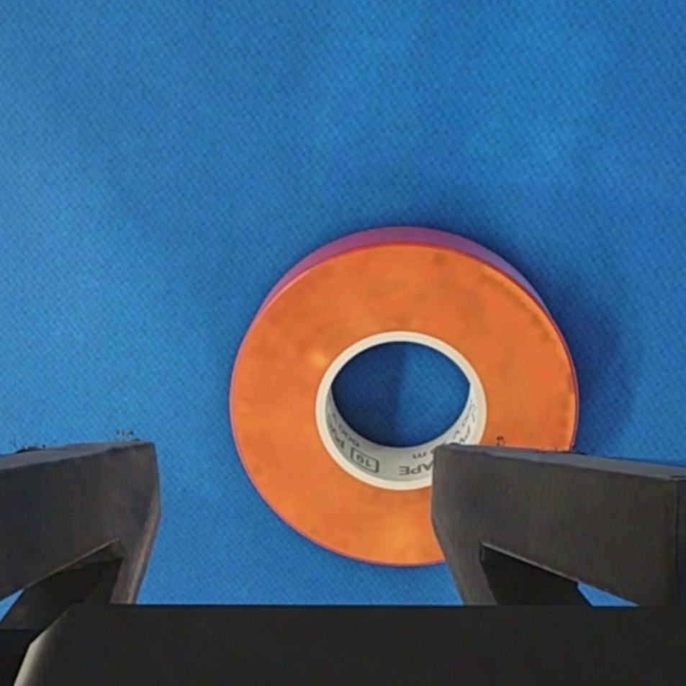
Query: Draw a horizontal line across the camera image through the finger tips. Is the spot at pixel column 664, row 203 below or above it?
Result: Above.
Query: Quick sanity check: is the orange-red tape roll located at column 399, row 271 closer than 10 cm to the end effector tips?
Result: Yes.
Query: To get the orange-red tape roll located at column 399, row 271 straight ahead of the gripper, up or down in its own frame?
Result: Up.
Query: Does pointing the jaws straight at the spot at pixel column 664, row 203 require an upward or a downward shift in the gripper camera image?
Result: Up.
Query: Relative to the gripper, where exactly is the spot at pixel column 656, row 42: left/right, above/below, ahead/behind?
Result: Right by 7.5 cm; up by 6.4 cm; forward by 6.6 cm.
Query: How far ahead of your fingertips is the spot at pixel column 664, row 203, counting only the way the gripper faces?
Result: 6.5 cm.
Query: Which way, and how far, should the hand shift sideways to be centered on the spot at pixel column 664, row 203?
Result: Right by 8.0 cm.
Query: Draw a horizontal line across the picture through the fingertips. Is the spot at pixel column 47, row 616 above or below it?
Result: Below.
